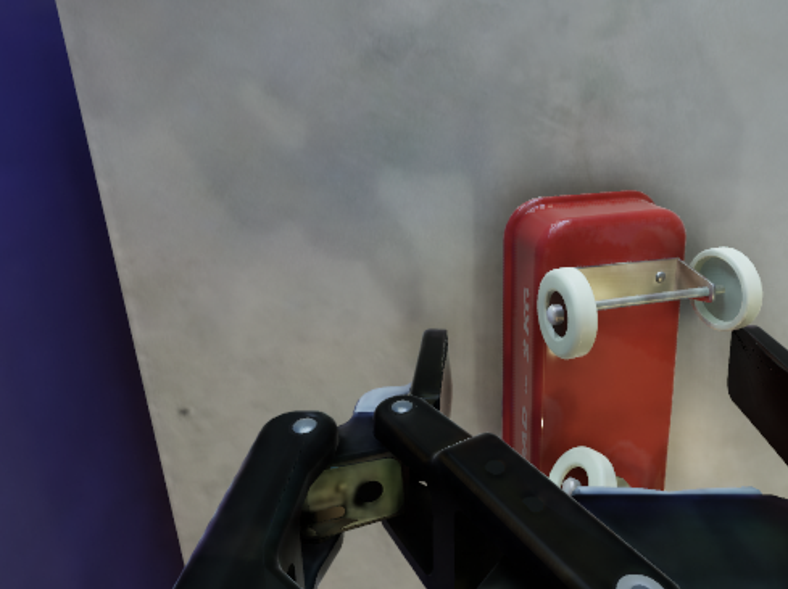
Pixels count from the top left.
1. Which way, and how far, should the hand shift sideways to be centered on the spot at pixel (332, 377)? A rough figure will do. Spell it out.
left eight centimetres
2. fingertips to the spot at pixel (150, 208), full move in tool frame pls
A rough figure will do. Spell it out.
left thirteen centimetres, up four centimetres and forward one centimetre
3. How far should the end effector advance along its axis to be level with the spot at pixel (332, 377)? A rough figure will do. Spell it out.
one centimetre
